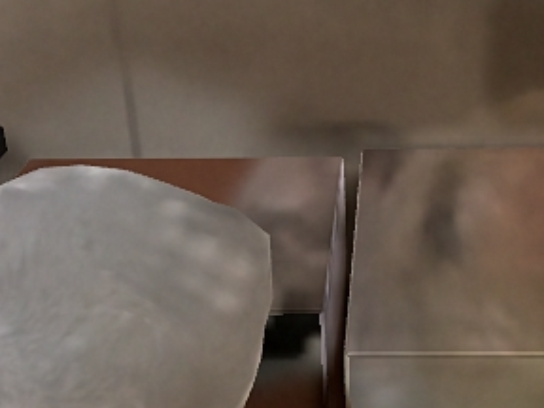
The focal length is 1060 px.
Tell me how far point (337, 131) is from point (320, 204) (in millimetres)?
132

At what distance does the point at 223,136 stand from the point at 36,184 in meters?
0.477

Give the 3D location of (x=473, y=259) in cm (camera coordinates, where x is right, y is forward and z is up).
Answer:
(17.5, 91.5, -4.8)

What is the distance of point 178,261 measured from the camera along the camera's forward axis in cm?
69.1

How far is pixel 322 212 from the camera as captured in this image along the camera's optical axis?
1.043 meters

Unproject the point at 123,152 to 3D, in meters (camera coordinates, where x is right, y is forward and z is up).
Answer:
(-0.162, 1.200, 0.056)

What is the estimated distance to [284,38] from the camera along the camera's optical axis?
44.36 inches

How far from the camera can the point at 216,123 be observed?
3.853ft

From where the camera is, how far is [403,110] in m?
1.144

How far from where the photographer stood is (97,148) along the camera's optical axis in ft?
3.943

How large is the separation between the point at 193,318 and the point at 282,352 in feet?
0.832

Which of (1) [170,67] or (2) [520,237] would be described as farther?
(1) [170,67]

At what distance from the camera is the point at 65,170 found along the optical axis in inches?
29.53

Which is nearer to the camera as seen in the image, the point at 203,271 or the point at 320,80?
the point at 203,271

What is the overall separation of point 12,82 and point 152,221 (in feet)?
1.699

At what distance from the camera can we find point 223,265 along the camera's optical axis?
700mm

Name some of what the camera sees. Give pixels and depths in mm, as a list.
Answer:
- white plastic bag (2, 344): 629 mm

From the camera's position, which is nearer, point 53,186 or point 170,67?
point 53,186
